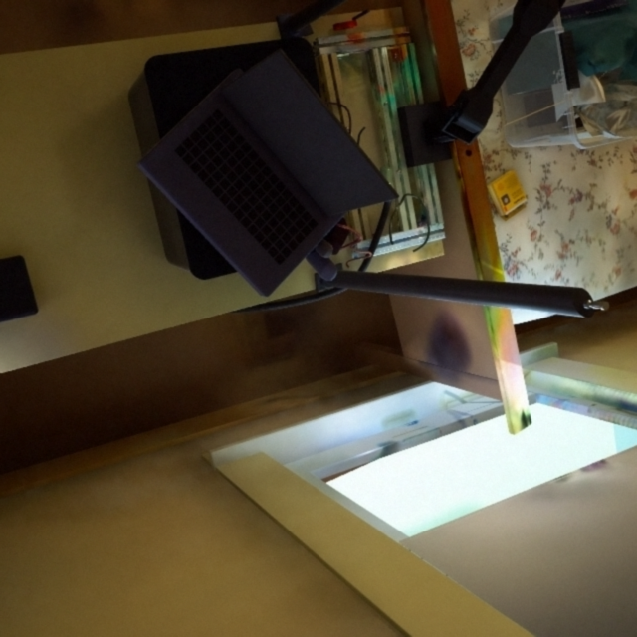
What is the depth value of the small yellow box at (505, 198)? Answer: 1.97 meters
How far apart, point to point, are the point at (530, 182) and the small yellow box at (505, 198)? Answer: 0.12 meters
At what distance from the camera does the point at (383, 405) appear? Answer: 2.22 meters
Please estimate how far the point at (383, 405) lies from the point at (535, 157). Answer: 0.80 meters
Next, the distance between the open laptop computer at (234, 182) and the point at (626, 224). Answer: 1.26 meters
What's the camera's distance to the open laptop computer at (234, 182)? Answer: 1.47 meters
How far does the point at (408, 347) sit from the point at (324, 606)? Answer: 1.17 meters
